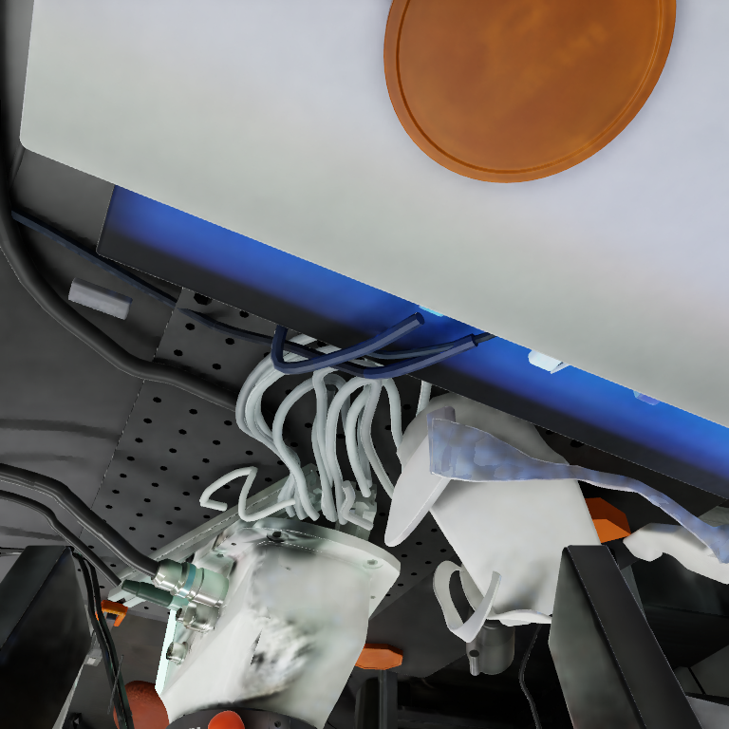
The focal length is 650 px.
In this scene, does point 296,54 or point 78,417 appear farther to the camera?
point 78,417

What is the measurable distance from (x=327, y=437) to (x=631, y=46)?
0.303m

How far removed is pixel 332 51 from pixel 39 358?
13.95 inches

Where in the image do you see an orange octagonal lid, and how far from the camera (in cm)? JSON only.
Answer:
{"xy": [385, 661], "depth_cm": 77.8}

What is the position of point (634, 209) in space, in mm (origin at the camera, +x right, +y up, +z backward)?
(77, 44, -184)

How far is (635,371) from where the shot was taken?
230 millimetres

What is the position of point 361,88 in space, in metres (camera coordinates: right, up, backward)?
(-0.001, 0.069, -0.161)

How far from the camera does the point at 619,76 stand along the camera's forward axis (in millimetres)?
155

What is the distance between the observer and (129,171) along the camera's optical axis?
17.9 centimetres

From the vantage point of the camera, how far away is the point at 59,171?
1.096 ft

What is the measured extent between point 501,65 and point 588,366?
11.5 centimetres

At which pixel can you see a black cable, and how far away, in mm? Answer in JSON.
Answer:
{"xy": [146, 569], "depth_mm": 468}

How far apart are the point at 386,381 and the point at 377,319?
0.114 metres

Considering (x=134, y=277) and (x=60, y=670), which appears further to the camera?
(x=134, y=277)

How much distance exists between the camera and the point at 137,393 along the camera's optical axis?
45.5 centimetres

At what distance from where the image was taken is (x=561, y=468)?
349mm

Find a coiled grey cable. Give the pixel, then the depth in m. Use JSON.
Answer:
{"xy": [253, 427], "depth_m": 0.423}

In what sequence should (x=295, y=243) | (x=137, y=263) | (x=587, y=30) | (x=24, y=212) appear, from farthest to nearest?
(x=24, y=212) > (x=137, y=263) > (x=295, y=243) > (x=587, y=30)

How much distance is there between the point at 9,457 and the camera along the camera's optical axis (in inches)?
20.18

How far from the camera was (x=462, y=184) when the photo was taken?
179mm
